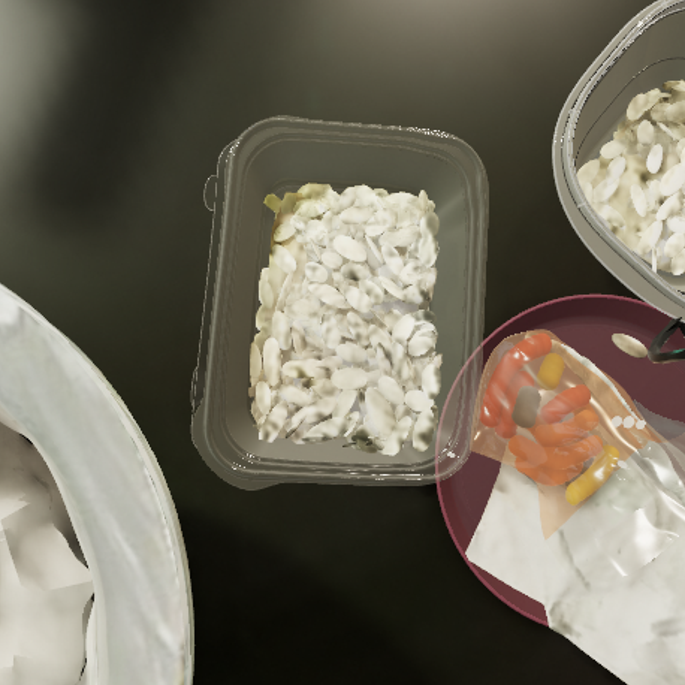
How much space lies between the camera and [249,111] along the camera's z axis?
0.635m

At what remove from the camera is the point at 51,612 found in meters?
0.468

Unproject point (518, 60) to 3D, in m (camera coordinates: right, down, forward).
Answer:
(0.104, -0.168, 0.648)

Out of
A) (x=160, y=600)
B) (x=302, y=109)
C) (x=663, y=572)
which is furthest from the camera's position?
(x=302, y=109)

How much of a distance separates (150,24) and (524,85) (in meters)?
0.220

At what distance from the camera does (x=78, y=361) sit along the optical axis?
341mm

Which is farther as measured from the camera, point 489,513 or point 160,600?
point 489,513

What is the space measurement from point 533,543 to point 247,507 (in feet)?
0.513

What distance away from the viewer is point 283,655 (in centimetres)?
61.3

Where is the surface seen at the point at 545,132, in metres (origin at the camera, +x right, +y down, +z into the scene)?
(0.120, -0.124, 0.645)

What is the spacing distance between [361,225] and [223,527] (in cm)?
18.2

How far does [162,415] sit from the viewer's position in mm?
618

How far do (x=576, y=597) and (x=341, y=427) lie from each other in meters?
0.154

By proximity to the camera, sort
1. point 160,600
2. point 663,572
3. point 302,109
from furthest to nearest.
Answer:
point 302,109 > point 663,572 > point 160,600

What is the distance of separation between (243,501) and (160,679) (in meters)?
0.281

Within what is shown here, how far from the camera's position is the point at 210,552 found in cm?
61.4

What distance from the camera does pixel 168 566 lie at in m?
0.337

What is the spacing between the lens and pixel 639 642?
22.76 inches

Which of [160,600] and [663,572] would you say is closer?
[160,600]

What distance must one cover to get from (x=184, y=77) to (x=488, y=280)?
20.9 centimetres

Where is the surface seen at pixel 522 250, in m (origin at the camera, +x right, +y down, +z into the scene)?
(0.105, -0.053, 0.639)

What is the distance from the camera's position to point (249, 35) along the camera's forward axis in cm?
63.8
